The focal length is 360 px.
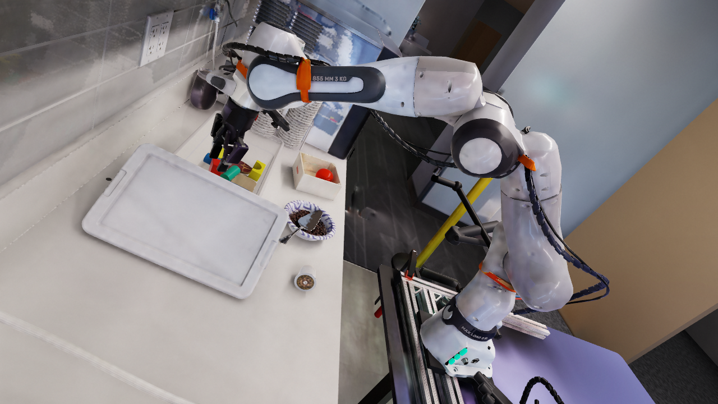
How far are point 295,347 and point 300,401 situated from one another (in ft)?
0.330

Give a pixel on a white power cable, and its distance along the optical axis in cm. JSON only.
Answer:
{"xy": [86, 356], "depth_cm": 41.9}

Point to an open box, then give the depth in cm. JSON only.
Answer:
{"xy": [307, 180], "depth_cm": 109.1}

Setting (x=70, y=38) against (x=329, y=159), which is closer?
(x=70, y=38)

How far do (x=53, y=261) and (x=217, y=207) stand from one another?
0.897ft

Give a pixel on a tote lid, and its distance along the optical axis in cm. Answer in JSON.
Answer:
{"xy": [159, 230], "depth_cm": 69.4}

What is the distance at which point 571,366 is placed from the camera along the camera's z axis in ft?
4.206

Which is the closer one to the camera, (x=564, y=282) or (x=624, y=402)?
(x=564, y=282)

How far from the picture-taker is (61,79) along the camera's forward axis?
1.833 ft

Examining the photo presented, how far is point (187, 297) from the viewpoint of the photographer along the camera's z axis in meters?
0.661

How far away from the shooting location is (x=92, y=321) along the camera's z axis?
0.555 metres

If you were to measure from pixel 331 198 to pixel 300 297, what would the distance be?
425 mm

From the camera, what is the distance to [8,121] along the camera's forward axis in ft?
1.606

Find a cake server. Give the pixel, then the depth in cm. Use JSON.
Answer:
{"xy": [308, 219], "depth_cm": 96.8}

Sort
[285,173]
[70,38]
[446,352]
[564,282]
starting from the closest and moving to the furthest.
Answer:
[70,38], [564,282], [446,352], [285,173]

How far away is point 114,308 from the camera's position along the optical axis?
584 millimetres

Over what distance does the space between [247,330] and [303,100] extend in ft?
1.423

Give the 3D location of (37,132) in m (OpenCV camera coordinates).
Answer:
(-0.498, -0.107, 0.557)

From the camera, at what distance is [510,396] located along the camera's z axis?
1009mm

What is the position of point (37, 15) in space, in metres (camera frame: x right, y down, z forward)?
(-0.409, -0.237, 0.459)

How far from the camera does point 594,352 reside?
1447 millimetres
